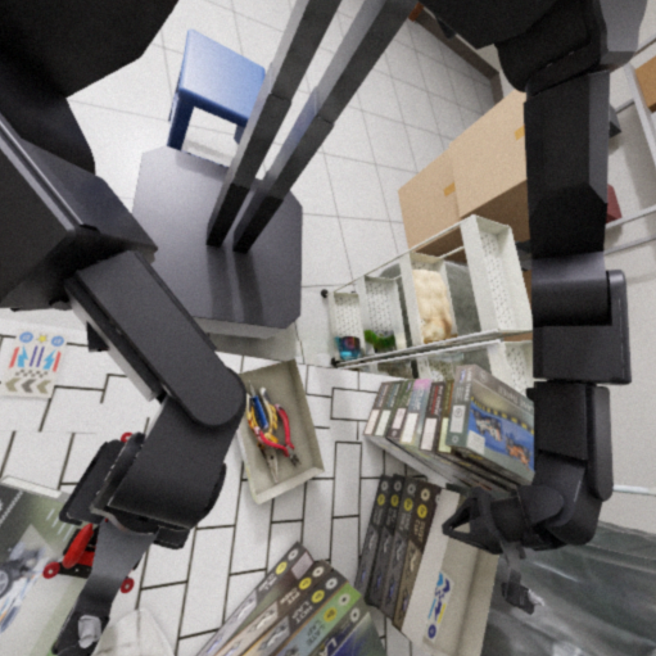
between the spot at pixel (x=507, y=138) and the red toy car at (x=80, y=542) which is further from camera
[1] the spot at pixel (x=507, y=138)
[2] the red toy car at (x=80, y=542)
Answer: [1]
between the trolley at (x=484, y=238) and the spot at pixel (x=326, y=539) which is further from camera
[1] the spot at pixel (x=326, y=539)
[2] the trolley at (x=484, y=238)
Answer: [2]
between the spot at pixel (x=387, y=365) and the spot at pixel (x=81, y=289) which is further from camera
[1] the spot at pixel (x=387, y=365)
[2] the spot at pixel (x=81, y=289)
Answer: [1]
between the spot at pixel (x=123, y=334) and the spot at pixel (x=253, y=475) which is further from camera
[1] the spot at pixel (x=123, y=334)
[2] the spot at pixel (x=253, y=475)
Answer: [2]
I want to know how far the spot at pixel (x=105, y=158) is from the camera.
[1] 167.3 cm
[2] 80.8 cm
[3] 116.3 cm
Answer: [3]
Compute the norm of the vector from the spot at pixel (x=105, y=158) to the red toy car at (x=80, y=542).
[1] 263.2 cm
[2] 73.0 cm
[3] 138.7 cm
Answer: [3]
